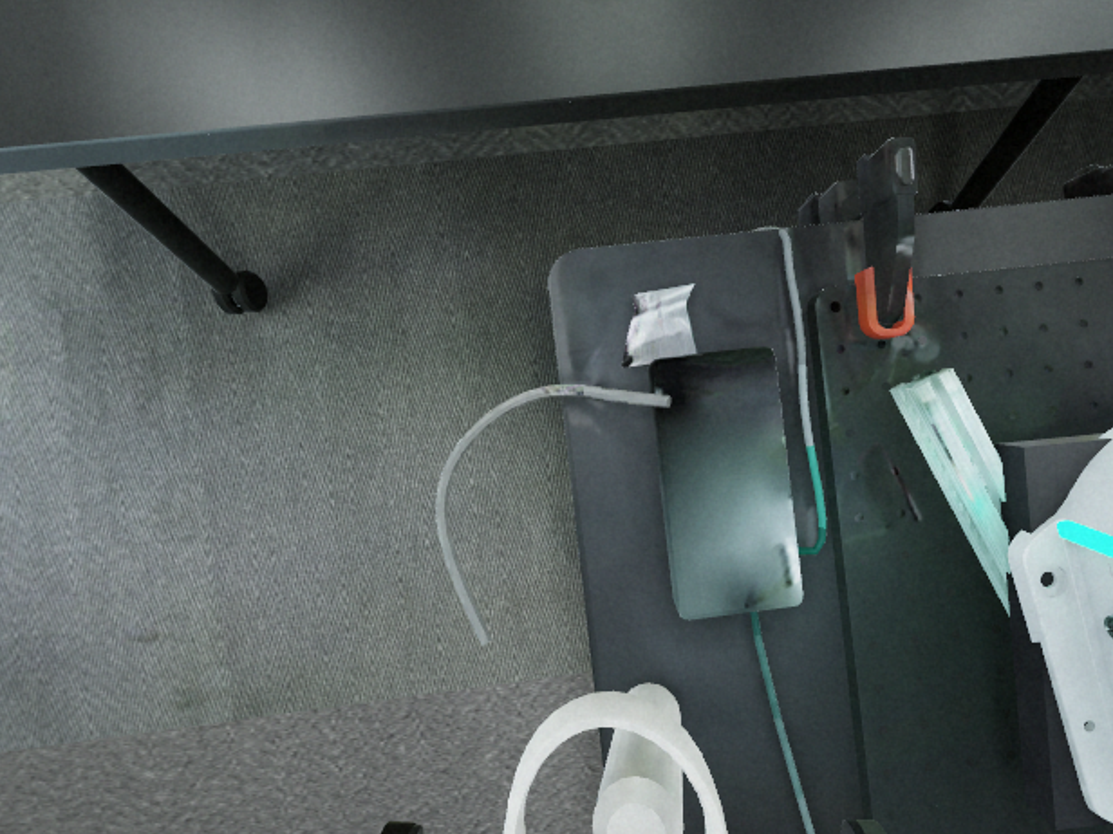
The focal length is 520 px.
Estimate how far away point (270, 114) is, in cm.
33.4
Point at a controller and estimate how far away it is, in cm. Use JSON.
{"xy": [636, 804], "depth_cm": 20.2}
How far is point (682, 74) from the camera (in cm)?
34.4
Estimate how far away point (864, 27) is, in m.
0.349
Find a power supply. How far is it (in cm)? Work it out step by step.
Position in the image: (694, 452)
Endpoints: (709, 352), (740, 613)
Size in the image = √((740 − 709)² + (613 − 352)²) = 263 px
Physical size ≈ 14.8 cm
Depth = focal length × physical size / size in the image = 520 × 14.8 / 263 = 29.3 cm
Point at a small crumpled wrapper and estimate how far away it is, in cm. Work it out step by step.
Position in the image: (664, 313)
Endpoints: (630, 326), (689, 324)
Size in the image = √((689 − 630)² + (326 − 324)²) = 59 px
Physical size ≈ 3.6 cm
Depth = focal length × physical size / size in the image = 520 × 3.6 / 59 = 31.7 cm
